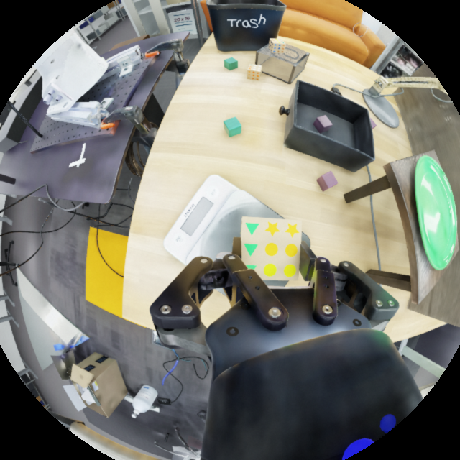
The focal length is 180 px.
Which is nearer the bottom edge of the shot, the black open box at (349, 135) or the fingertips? the fingertips
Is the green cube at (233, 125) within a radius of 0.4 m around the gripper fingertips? yes
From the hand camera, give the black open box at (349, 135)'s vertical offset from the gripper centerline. up by 0.164 m
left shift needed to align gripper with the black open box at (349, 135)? no
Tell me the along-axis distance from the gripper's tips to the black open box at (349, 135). approximately 0.198 m
